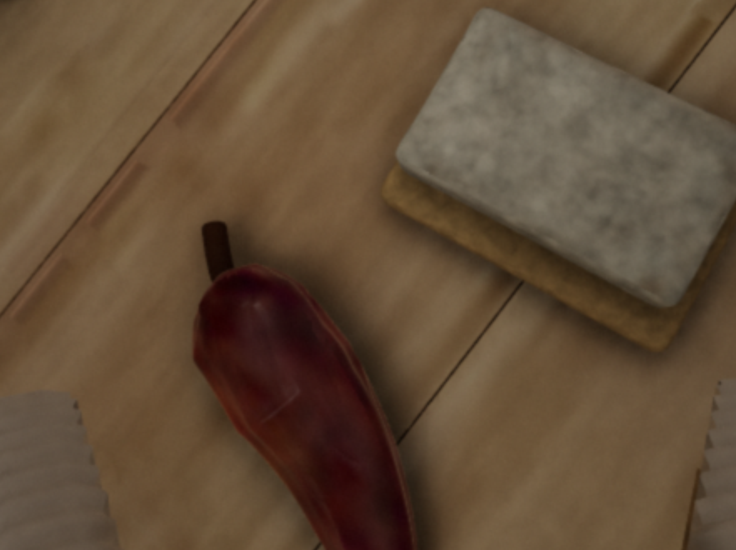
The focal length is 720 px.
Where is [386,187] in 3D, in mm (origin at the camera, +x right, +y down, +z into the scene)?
(7, -32, 260)

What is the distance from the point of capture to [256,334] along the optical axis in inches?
9.43

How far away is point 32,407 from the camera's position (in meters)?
0.101

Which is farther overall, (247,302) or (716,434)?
(247,302)

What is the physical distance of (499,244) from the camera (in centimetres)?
25.2

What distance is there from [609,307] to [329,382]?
9.8 centimetres

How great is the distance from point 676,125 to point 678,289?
5.4cm

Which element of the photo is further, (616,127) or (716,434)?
(616,127)

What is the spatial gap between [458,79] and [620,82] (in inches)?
2.12

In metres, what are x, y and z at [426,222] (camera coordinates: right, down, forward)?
(0.021, -0.019, 0.258)

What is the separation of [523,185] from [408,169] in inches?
1.58

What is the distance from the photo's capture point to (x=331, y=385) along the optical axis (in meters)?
0.240

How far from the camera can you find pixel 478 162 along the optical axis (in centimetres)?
24.0

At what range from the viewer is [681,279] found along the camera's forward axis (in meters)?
0.228

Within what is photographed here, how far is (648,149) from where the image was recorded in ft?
0.763

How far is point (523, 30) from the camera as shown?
242 mm
